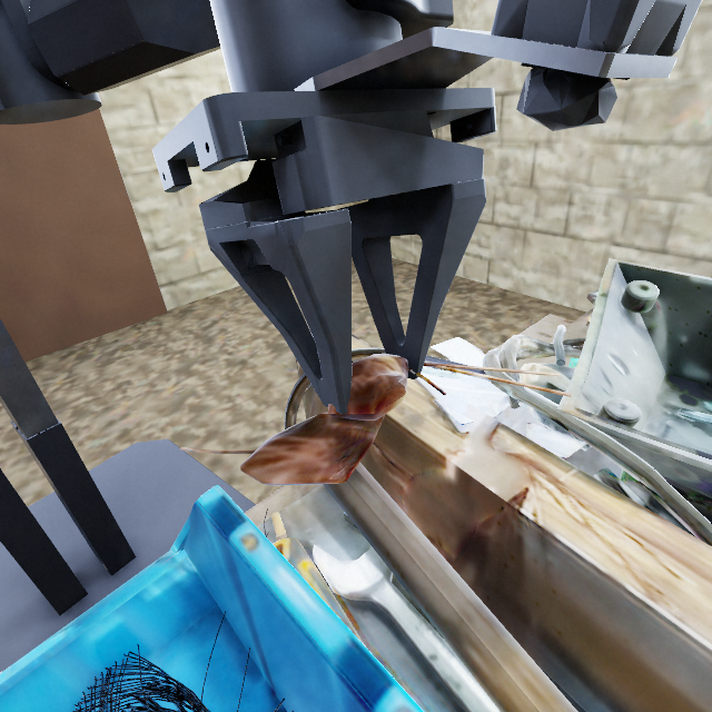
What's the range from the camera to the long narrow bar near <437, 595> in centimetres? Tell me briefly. About 16.4 centimeters from the camera.
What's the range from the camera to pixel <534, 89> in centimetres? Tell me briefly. About 8.2 centimeters from the camera.
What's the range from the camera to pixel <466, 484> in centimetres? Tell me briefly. About 21.0 centimeters from the camera.
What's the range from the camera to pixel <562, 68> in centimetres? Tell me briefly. About 7.3 centimeters from the camera.
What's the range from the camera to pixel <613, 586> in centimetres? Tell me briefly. About 16.0 centimeters from the camera.
